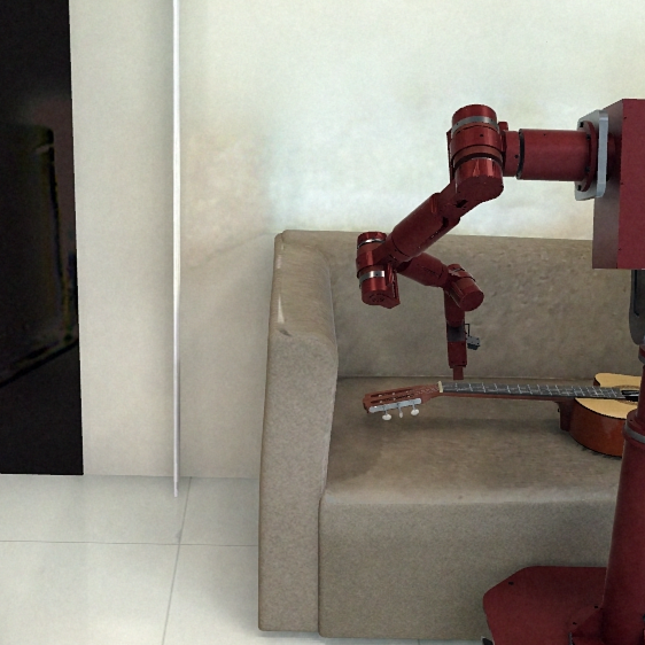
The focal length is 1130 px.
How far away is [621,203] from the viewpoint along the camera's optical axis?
1993mm

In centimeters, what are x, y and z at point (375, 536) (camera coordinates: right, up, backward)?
(12.0, -48.3, -256.0)

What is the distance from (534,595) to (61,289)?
156.9 cm

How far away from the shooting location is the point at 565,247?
10.203ft

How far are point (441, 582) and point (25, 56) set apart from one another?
5.654 feet

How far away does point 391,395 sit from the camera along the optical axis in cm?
278.0

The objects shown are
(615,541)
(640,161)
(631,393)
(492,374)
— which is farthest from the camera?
(492,374)

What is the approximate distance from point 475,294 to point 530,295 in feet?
2.243

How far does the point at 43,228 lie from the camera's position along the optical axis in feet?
10.327

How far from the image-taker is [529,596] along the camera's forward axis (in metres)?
2.465

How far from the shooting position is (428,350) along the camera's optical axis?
3092mm

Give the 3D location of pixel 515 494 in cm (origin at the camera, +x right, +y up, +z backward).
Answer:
(43.5, -38.6, -255.3)

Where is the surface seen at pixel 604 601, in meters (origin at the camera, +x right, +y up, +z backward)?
(0.567, -0.562, -2.290)

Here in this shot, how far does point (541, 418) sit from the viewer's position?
112.98 inches

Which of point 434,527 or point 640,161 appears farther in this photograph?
point 434,527

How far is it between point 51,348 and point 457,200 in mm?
1618

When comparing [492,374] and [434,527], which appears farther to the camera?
[492,374]

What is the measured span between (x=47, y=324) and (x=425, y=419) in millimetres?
1144

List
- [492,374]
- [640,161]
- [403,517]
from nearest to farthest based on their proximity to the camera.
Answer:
1. [640,161]
2. [403,517]
3. [492,374]

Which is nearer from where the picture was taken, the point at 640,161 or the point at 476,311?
the point at 640,161

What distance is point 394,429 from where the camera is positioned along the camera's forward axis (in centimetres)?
279.7

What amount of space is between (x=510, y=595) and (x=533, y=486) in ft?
0.836

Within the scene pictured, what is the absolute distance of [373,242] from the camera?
2.262 meters
